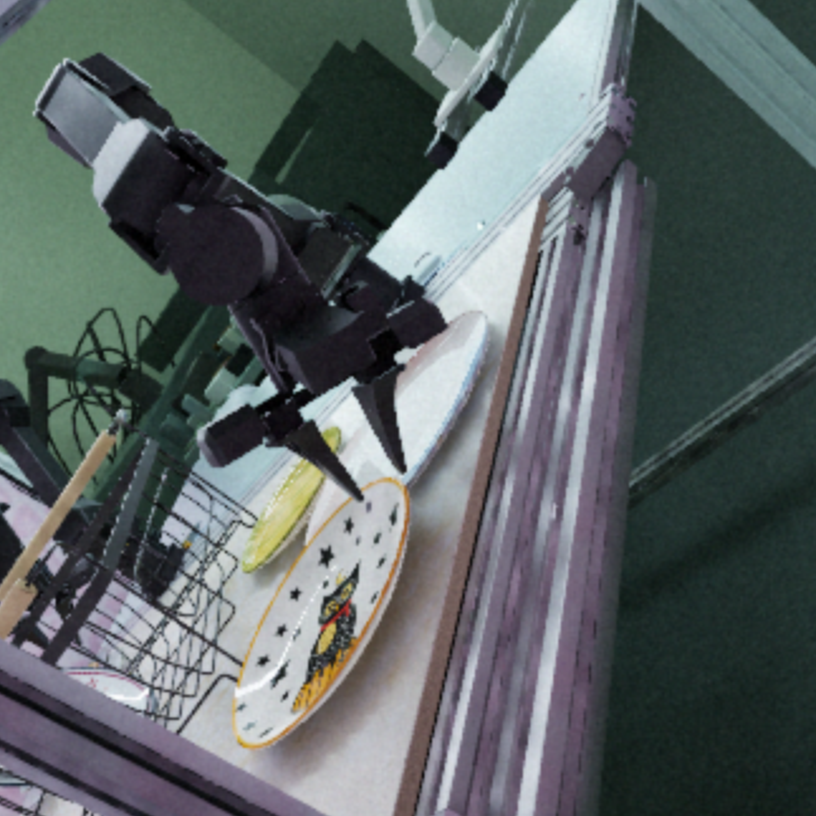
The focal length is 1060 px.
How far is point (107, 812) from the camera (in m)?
0.395
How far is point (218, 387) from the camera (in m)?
2.520
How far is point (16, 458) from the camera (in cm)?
154.8
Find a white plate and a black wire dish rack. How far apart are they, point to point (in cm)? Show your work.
White plate: pixel (294, 627), depth ≈ 82.0 cm
Black wire dish rack: pixel (11, 594), depth ≈ 80.4 cm
Difference in the image plane ≈ 21.4 cm
Depth difference = 82.0 - 80.4 = 1.6 cm
Straight-line distance = sqrt(difference in the image plane^2 + depth difference^2) = sqrt(21.4^2 + 1.6^2) = 21.5 cm
